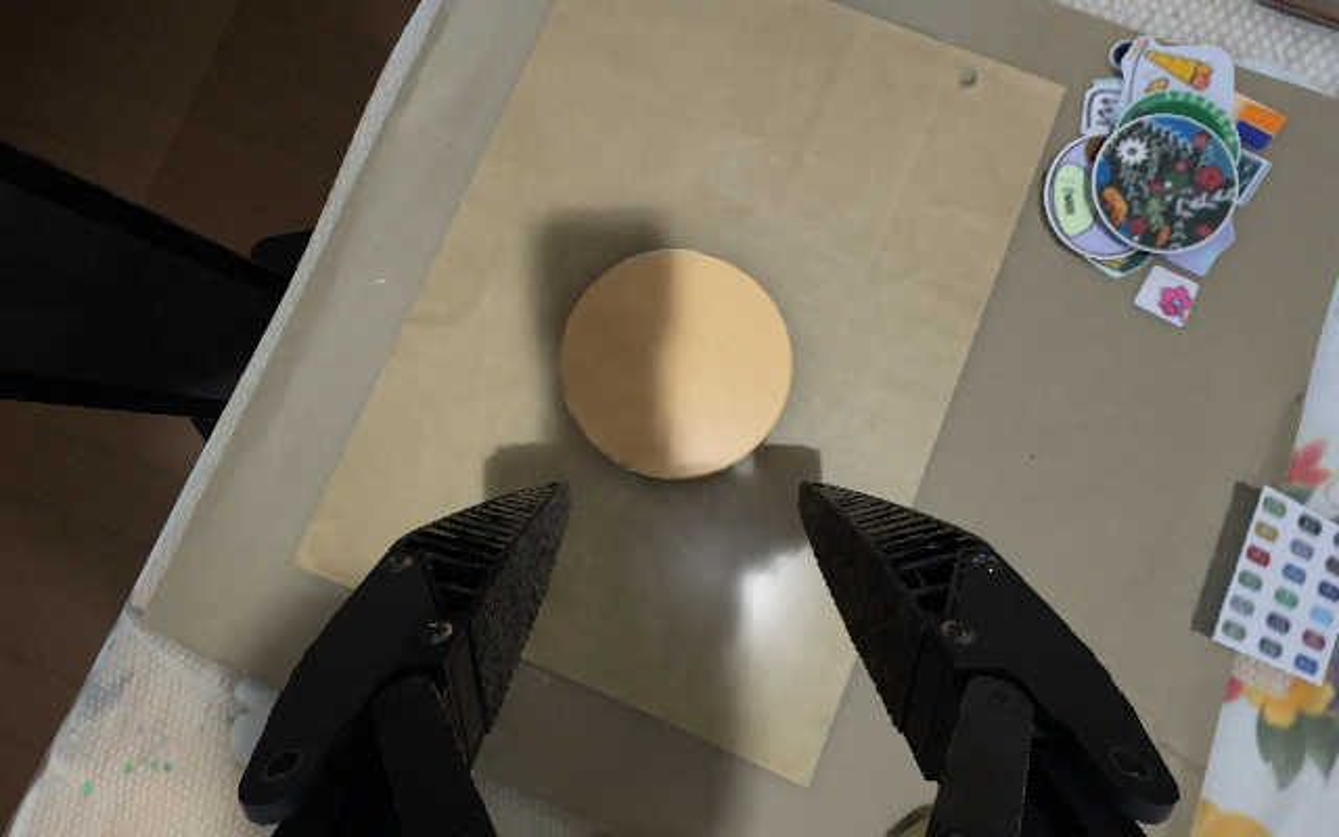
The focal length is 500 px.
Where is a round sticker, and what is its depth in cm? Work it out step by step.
Location: (1187, 193)
Edge pixels: (1092, 183), (1238, 183)
Span in the image = 1238 - 1092 = 146 px
True span ≈ 6.1 cm
Depth = focal length * true span / span in the image = 500 * 6.1 / 146 = 20.9 cm
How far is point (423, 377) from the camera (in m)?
0.214
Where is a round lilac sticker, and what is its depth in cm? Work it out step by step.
Location: (1074, 212)
Edge pixels: (1072, 142), (1098, 259)
Span in the image = sqrt((1098 - 1072)^2 + (259 - 142)^2) = 120 px
True span ≈ 5.3 cm
Depth = focal length * true span / span in the image = 500 * 5.3 / 120 = 22.1 cm
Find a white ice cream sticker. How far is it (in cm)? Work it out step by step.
Location: (1206, 78)
Edge pixels: (1124, 79), (1233, 79)
Span in the image = 1233 - 1124 = 109 px
True span ≈ 4.8 cm
Depth = focal length * true span / span in the image = 500 * 4.8 / 109 = 22.0 cm
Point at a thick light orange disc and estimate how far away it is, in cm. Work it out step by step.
Location: (691, 342)
Edge pixels: (559, 364), (792, 364)
Span in the image = 792 - 559 = 233 px
True span ≈ 9.3 cm
Depth = focal length * true span / span in the image = 500 * 9.3 / 233 = 20.0 cm
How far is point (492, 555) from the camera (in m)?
0.106
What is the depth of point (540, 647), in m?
0.204
